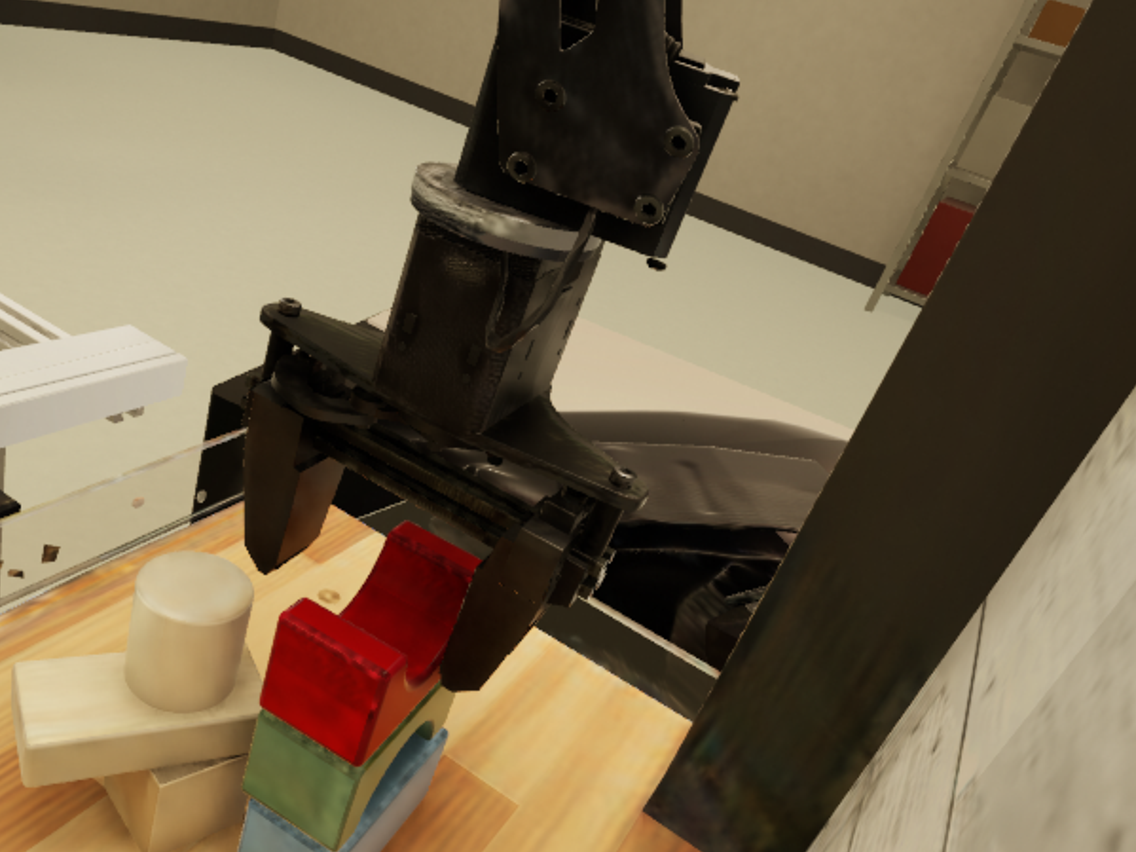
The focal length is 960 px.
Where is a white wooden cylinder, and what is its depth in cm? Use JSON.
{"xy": [207, 644], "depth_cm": 22.7}
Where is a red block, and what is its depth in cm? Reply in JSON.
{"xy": [414, 610], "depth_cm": 25.0}
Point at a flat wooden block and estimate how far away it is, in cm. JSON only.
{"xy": [112, 733], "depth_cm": 22.8}
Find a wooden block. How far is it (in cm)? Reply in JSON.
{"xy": [179, 818], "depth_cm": 25.0}
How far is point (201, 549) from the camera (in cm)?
37.2
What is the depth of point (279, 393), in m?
0.220
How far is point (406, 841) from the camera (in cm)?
28.0
